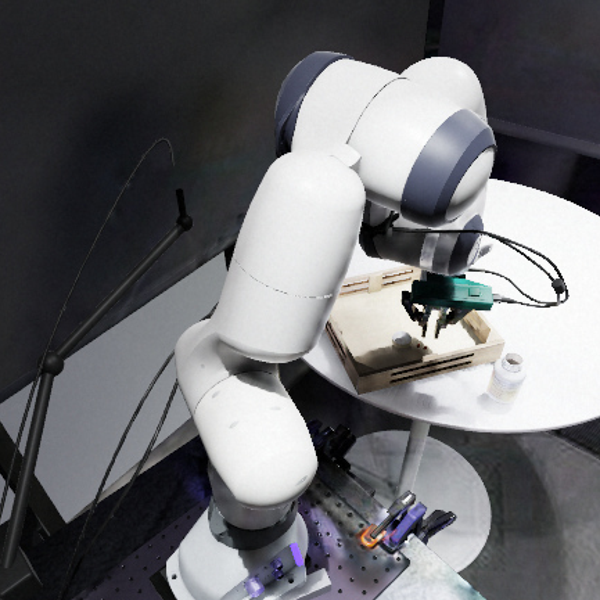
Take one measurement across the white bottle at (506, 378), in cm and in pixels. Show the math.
Real span ≈ 9.8 cm
Opposite edges: (499, 402), (515, 353)
Apparent span = √((515 - 499)² + (402 - 353)²) = 52 px
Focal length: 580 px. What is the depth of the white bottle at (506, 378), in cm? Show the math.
Distance from the camera = focal length × real span / apparent span = 580 × 9.8 / 52 = 109.3 cm
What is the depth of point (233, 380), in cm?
62.9
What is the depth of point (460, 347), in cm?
117.9
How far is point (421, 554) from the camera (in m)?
0.910
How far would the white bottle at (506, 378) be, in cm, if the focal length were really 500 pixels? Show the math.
Distance from the camera = focal length × real span / apparent span = 500 × 9.8 / 52 = 94.2 cm
